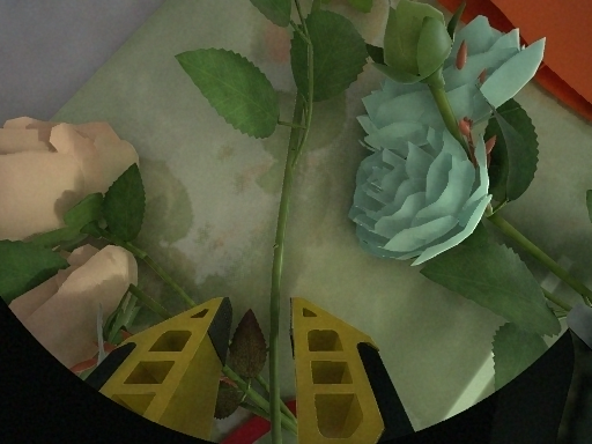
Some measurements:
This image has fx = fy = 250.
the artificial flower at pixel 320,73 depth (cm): 12.7
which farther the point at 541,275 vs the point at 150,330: point at 541,275
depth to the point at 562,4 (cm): 14.8
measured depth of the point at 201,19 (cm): 16.6
